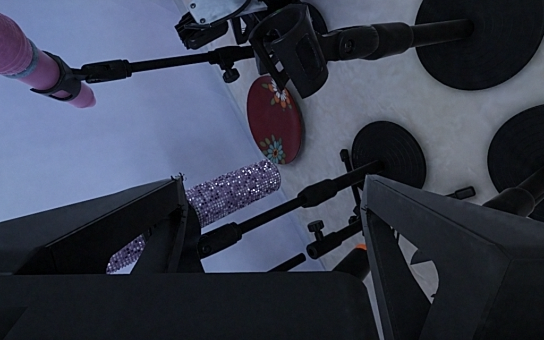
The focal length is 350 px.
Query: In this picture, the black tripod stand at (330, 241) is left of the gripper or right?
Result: right
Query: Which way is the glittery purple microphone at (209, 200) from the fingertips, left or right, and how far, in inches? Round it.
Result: 2 left
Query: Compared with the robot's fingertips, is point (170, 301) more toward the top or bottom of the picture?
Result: Bottom.
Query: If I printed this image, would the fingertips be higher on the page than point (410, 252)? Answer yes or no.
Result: Yes.
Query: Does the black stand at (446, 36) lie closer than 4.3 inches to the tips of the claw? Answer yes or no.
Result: No.
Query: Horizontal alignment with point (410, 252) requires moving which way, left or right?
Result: right
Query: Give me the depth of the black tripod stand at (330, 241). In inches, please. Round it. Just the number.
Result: 16
